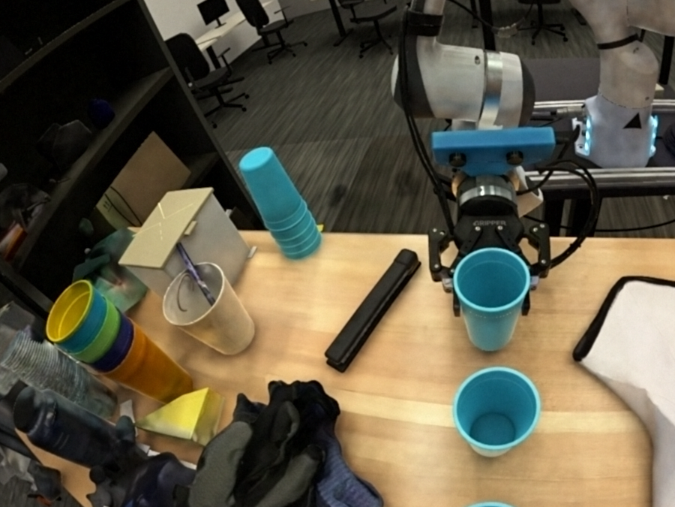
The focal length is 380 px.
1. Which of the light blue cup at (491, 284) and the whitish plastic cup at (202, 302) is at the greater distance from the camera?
In this photo, of the light blue cup at (491, 284) and the whitish plastic cup at (202, 302), the more distant one is the whitish plastic cup.
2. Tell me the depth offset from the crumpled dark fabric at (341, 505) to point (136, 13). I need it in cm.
Seen from the camera, point (136, 13) lies further off than the crumpled dark fabric at (341, 505) by about 74.9 cm.
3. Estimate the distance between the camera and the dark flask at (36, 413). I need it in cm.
The distance between the lens and the dark flask at (36, 413) is 35.3 cm.
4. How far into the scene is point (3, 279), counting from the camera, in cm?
The depth at point (3, 279) is 76.9 cm.
